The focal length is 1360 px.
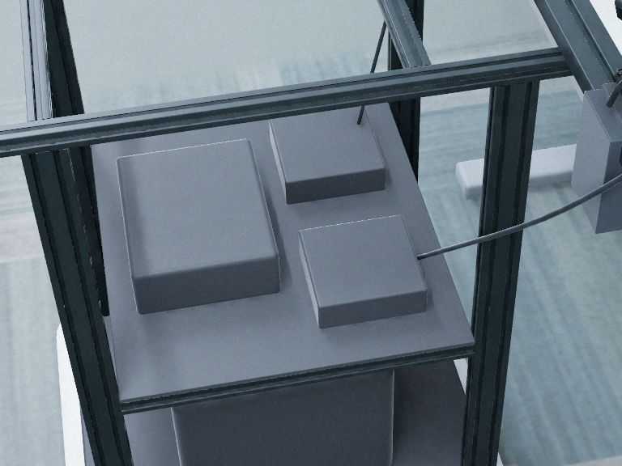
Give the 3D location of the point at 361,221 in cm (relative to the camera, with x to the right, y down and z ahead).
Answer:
(5.7, -1.3, 152.7)

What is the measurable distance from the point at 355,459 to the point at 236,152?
1.326ft

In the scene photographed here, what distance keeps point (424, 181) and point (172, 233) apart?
3.405ft

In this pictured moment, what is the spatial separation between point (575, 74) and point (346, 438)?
2.035 feet

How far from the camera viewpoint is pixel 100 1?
9.472 ft

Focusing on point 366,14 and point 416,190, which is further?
point 366,14

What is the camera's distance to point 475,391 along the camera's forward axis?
1.51 m

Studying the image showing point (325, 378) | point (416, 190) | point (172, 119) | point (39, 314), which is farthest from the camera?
point (39, 314)

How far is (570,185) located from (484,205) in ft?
3.77

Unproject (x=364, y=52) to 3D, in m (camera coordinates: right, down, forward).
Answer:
(0.107, -0.364, 2.733)

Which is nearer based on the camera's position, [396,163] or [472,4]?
[396,163]

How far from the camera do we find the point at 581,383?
211.4 centimetres

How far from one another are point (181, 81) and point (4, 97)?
348mm

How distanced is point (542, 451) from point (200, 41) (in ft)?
3.88

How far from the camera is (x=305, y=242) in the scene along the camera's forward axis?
4.939ft

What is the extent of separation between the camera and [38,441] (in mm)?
2066

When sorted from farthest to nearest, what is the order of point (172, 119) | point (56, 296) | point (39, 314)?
point (39, 314) > point (56, 296) > point (172, 119)

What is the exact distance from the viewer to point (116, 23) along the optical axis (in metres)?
2.83

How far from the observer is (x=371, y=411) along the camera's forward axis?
1.59 m

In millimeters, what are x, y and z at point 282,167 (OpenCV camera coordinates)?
(-34, -77, 1596)

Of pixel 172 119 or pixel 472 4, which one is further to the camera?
pixel 472 4

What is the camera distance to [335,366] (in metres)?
1.43

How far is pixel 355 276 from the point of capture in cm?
146.6
